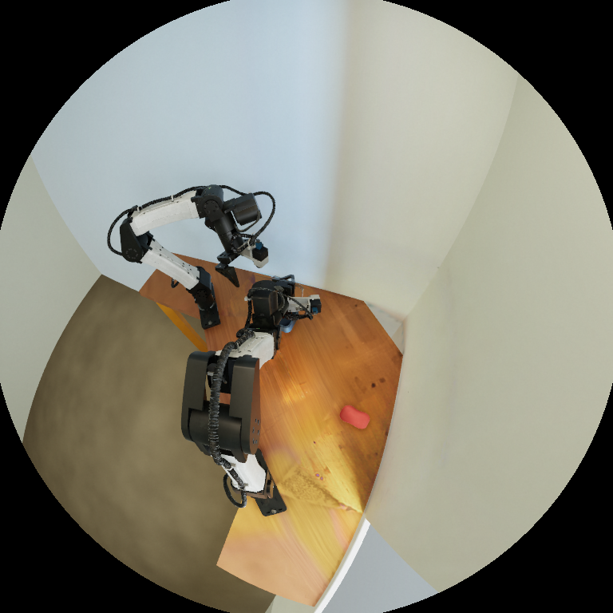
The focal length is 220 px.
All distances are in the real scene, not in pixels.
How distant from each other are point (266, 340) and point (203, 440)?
0.22 metres

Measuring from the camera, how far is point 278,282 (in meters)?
0.58

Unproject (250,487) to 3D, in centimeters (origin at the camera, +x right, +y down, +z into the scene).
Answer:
(-10.6, 33.9, 30.0)

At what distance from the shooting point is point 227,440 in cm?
20.6

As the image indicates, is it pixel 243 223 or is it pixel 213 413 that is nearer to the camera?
pixel 213 413

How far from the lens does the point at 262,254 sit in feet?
1.63

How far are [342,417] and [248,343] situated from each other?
0.38 meters

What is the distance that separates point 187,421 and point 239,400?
2.95 inches

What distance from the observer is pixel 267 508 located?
0.39 metres

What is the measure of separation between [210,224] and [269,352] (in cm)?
35.0

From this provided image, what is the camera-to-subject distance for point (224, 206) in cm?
47.2

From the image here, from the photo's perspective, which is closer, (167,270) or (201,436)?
(201,436)

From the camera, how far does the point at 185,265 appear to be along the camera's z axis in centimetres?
58.3

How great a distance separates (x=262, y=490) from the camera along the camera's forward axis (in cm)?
32.1

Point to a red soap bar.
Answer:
(351, 413)

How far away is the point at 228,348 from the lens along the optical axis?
242 millimetres

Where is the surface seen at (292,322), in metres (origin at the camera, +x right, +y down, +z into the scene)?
(-0.045, 0.053, 0.706)

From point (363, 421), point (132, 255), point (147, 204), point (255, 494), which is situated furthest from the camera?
point (363, 421)
